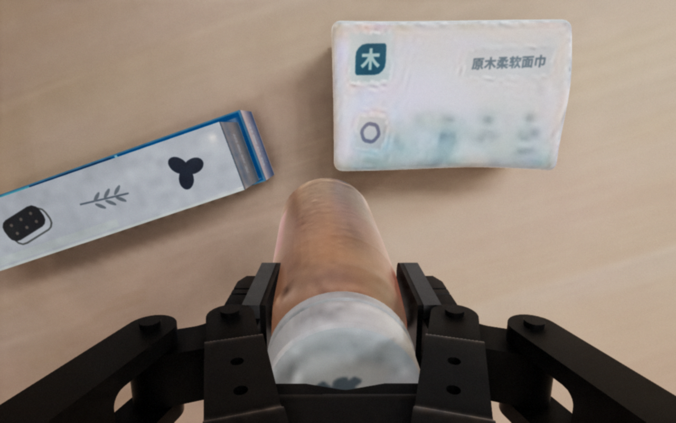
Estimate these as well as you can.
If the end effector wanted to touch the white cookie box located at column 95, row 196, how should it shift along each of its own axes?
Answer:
left by 5.9 inches, up by 0.4 inches, forward by 4.9 inches
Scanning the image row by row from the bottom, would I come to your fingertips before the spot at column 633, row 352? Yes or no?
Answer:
no
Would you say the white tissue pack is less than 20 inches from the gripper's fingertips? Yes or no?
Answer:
yes
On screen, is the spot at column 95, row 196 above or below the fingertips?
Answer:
above
